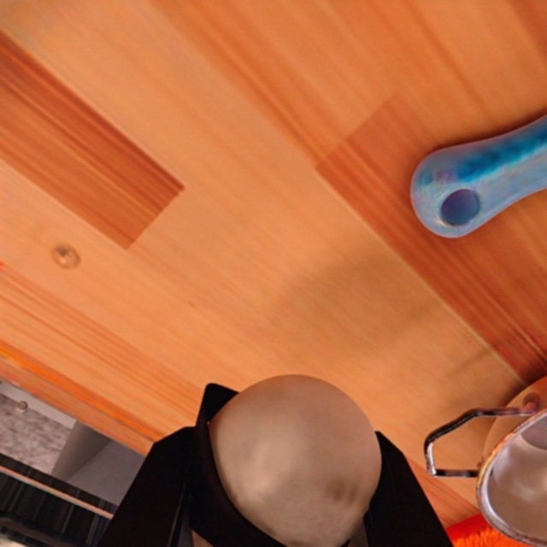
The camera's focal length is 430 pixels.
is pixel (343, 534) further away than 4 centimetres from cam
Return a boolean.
True
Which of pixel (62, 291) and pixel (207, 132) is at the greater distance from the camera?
Seen from the camera, of pixel (62, 291) and pixel (207, 132) the further one is pixel (62, 291).
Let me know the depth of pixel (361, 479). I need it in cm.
The distance from the camera to pixel (361, 479) comes out to 8.1 centimetres.
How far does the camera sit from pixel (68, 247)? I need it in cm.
The range from the camera to pixel (68, 247) is 13.9 centimetres.
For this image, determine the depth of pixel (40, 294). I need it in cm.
The camera is separated from pixel (40, 294) by 14.8 centimetres.
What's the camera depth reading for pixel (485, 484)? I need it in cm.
The distance between the lens and pixel (485, 484) is 15.6 centimetres.
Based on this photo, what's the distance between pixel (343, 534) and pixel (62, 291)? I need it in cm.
The distance from pixel (343, 534) to pixel (62, 291) is 11.5 centimetres.
